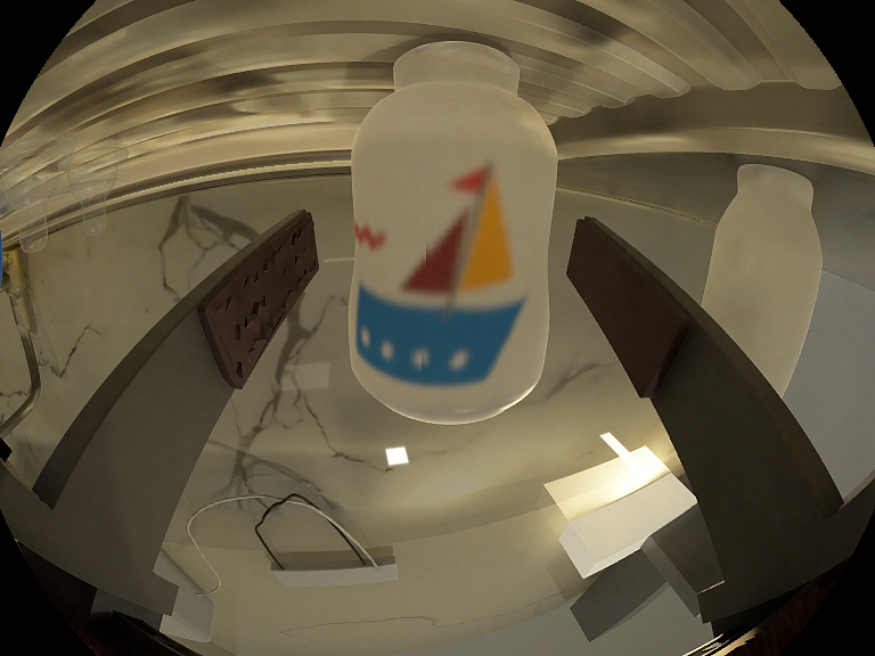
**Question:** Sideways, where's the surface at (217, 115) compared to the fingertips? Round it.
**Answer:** 9 cm to the left

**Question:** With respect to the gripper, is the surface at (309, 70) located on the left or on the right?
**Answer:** Left

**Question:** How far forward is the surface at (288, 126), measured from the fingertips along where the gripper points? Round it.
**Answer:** ~6 cm

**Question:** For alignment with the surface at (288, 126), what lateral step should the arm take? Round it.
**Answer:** 7 cm to the left

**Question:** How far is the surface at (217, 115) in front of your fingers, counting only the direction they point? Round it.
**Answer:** ~2 cm

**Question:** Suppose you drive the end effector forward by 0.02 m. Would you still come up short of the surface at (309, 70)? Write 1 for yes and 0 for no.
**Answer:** 0

